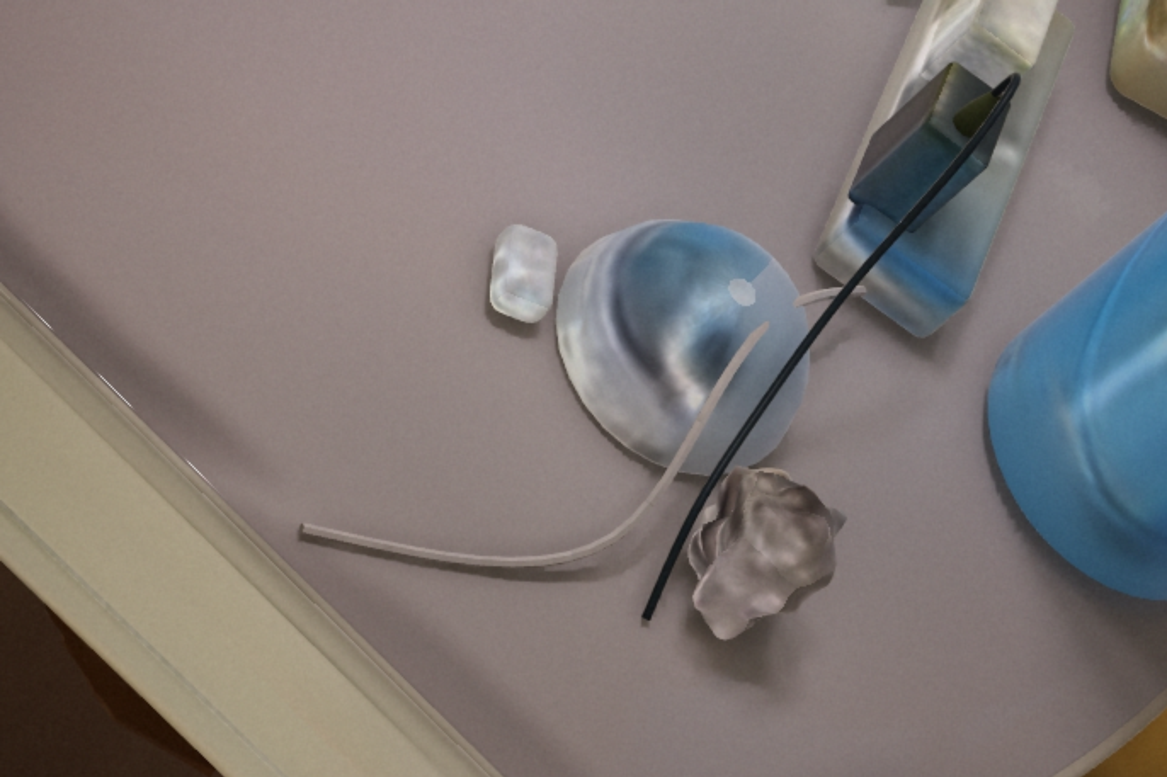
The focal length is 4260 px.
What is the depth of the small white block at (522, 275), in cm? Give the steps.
Actual size ≈ 3.7 cm
Opposite edges: (518, 319), (528, 227)
Apparent size = √((528 - 518)² + (319 - 227)²) = 93 px
Distance from the camera = focal length · actual size / apparent size = 4260 · 3.7 / 93 = 169.5 cm
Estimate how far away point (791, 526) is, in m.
1.596
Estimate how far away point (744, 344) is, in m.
1.642
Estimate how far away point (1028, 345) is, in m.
1.750
